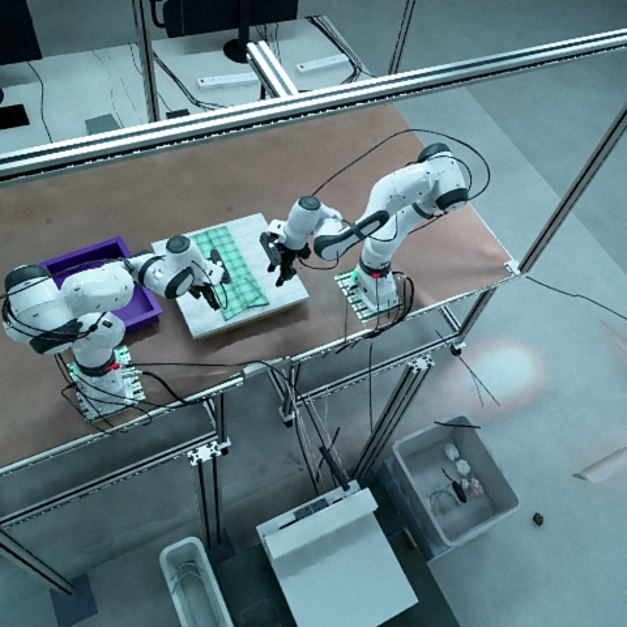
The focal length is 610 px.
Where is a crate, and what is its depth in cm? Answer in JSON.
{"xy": [419, 480], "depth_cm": 261.0}
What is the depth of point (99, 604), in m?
2.35
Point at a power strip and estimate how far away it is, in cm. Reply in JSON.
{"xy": [214, 84], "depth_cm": 292.7}
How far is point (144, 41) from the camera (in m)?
2.22
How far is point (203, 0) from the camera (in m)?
2.83
